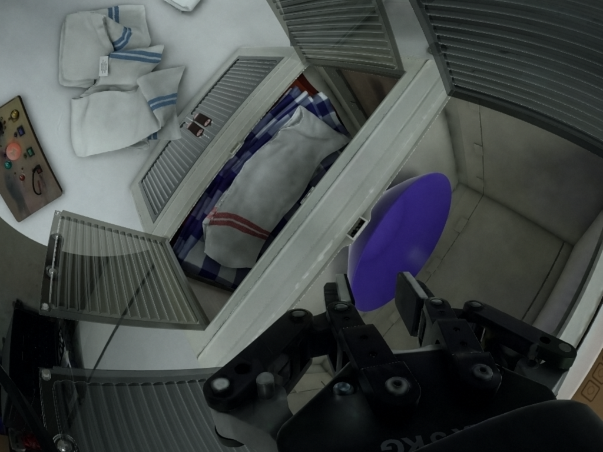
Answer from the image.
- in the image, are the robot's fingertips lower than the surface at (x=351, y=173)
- yes
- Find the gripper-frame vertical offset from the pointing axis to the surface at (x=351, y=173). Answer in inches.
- up: 2.4 inches
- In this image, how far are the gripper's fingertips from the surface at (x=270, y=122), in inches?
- 14.4 inches
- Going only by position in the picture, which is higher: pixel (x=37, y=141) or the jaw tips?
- pixel (x=37, y=141)
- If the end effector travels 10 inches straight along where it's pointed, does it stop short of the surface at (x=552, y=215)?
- no
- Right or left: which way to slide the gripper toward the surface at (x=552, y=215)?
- right
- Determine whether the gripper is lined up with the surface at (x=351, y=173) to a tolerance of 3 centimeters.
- no
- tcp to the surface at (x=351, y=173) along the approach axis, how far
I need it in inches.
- 5.4 inches
